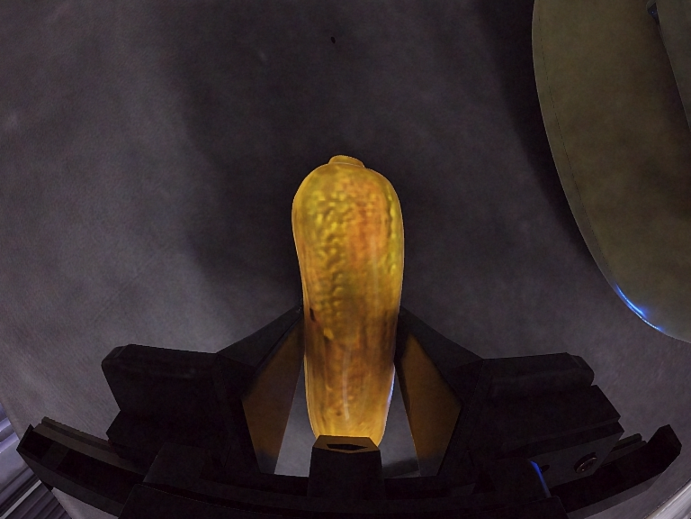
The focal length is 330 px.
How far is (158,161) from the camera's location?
0.467 feet

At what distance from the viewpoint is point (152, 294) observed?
151 mm

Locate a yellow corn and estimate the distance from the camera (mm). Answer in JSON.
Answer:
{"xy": [365, 259], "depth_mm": 105}

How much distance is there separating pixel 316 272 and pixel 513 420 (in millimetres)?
73

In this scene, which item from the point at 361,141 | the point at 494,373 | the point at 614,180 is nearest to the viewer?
the point at 494,373

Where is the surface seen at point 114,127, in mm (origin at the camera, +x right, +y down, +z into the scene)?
(-123, -70, 139)

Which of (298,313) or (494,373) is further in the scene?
(298,313)

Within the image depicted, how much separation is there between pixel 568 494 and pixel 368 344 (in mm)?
78

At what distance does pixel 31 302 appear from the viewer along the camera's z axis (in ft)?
0.499

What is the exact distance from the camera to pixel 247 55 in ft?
0.446

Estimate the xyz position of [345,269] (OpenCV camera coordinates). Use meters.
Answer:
(0.000, 0.003, 0.104)

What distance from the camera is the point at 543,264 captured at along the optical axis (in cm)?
14.9

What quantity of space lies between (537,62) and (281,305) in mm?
158

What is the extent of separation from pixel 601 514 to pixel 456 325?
0.275 meters

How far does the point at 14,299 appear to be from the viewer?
0.152 metres

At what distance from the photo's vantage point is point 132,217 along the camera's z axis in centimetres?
14.6

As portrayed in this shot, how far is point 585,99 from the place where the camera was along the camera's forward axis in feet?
0.278

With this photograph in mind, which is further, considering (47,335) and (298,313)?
(47,335)
